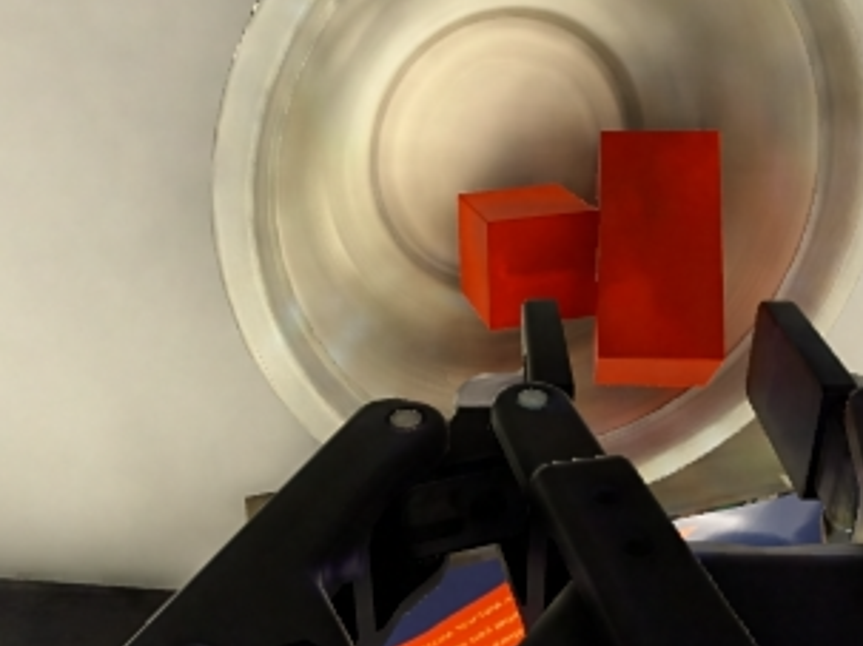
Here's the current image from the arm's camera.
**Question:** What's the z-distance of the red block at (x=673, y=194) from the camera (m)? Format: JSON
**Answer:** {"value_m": 0.207}

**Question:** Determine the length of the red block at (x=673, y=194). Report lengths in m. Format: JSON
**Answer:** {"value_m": 0.065}

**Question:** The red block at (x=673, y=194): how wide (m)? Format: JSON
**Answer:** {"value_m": 0.029}

